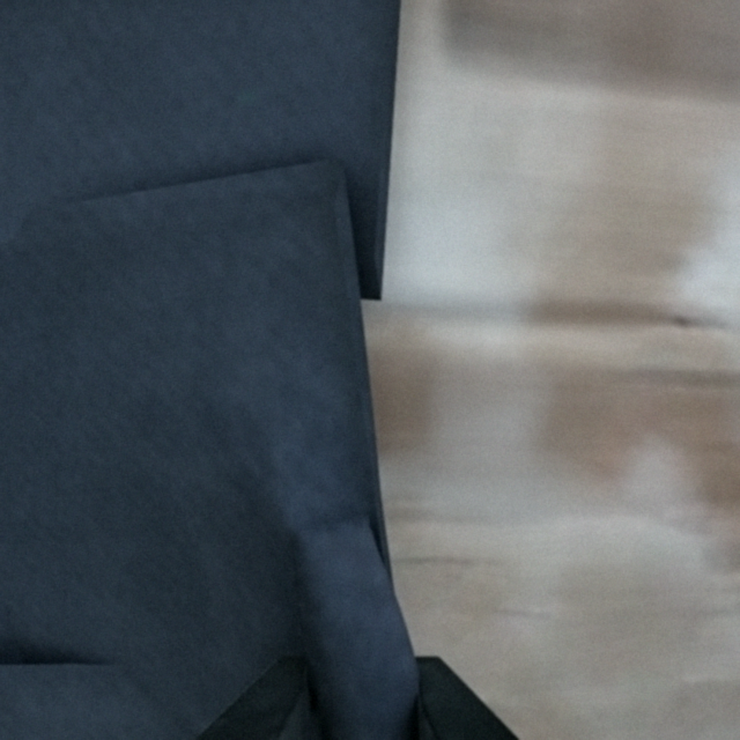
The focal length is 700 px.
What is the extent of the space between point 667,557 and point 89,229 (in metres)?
0.144

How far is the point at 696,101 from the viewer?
147 mm

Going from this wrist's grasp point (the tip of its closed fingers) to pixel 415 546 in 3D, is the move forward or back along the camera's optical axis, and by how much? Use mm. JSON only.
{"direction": "forward", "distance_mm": 54}

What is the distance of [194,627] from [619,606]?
10.3 cm

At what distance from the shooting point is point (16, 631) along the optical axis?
5.04 inches

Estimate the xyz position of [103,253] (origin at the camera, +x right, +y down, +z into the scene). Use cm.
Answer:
(-3.9, -1.7, 10.2)

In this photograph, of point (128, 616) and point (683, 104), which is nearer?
point (128, 616)

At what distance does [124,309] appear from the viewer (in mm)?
103

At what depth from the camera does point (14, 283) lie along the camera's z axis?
0.108m

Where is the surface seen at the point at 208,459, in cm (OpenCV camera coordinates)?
(-2.3, 1.3, 10.1)

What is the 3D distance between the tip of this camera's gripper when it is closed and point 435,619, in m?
0.062

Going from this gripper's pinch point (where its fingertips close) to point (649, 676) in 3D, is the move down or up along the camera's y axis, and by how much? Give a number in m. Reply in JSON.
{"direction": "down", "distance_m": 0.031}

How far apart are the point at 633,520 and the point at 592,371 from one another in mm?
38

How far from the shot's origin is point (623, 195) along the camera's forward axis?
147 millimetres

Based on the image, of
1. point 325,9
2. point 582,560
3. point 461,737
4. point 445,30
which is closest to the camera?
point 461,737

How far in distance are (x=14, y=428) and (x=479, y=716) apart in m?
0.086

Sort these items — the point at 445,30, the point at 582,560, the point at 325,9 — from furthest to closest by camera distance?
the point at 582,560, the point at 445,30, the point at 325,9

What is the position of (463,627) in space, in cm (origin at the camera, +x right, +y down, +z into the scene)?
(2.1, 5.7, 15.6)

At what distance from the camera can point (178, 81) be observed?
0.335 feet

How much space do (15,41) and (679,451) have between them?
152mm

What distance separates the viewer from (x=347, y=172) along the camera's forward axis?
0.327 feet

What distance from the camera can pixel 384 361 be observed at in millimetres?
141

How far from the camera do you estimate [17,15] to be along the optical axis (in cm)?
10.5

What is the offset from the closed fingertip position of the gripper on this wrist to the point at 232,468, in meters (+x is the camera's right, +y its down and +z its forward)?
(-0.018, -0.030, 0.003)

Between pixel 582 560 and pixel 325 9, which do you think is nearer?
pixel 325 9

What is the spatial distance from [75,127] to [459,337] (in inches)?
3.13
